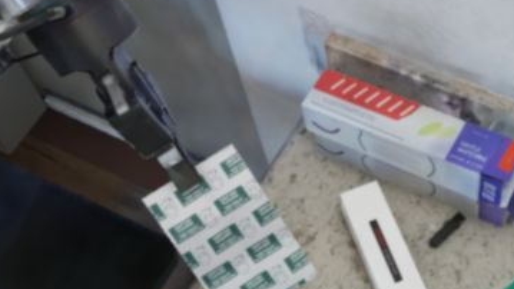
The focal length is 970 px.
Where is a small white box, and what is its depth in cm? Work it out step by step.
Pixel: (390, 252)
Edge pixels: (365, 270), (409, 251)
Size in the image = √((409 - 365)² + (270 - 251)²) = 48 px
True size ≈ 4.7 cm
Depth = focal length · true size / size in the image = 970 · 4.7 / 48 = 95.0 cm
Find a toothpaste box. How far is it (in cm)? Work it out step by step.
Pixel: (351, 102)
Edge pixels: (399, 167), (425, 106)
Size in the image = √((425 - 399)² + (167 - 106)²) = 66 px
True size ≈ 6.7 cm
Depth = focal length · true size / size in the image = 970 · 6.7 / 66 = 98.5 cm
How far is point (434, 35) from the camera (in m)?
0.96
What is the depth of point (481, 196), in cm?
94.2
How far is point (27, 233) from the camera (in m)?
1.11
